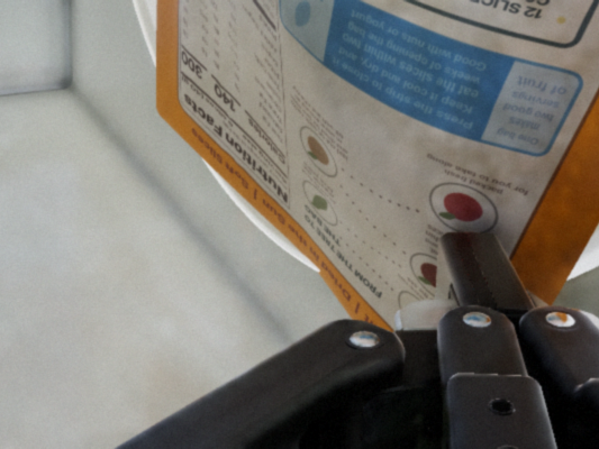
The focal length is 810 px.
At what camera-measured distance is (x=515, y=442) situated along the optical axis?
0.294 feet

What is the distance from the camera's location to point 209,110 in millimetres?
241

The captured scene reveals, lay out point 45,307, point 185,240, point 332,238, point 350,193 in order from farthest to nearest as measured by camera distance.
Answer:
point 185,240 → point 45,307 → point 332,238 → point 350,193

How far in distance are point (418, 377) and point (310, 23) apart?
0.245 ft

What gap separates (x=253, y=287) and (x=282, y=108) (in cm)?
9.9

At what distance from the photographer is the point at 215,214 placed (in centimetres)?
29.4

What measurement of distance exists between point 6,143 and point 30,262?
0.282ft

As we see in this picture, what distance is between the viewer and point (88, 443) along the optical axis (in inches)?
8.72

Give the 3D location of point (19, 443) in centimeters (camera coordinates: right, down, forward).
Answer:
(-7.5, 5.9, 21.9)

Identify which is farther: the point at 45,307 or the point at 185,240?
the point at 185,240

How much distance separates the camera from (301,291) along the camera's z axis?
9.97 inches

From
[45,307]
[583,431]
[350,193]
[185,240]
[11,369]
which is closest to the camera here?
[583,431]

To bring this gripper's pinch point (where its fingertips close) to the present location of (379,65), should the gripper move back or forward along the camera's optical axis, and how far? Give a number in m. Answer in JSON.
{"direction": "back", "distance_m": 0.019}

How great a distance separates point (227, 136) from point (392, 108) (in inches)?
3.67

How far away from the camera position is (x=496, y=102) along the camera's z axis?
0.15 m

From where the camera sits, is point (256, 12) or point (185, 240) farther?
point (185, 240)

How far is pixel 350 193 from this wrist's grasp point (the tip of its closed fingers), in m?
0.04

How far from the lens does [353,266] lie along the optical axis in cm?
21.5

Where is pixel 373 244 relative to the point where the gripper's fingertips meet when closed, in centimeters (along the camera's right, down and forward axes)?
(-1.7, -0.6, 2.6)

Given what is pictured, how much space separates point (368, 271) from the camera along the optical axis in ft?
0.69

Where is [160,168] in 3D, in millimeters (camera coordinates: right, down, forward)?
(-56, -23, 328)

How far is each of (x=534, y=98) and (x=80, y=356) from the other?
16.4 cm

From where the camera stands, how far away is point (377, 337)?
12.0 cm

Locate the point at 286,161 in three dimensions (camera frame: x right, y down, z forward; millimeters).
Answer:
(-4, -17, 214)

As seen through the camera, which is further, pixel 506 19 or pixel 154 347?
pixel 154 347

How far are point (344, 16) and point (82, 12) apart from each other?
0.25 meters

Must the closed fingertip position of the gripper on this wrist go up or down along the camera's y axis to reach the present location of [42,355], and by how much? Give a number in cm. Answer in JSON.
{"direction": "down", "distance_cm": 2.9}
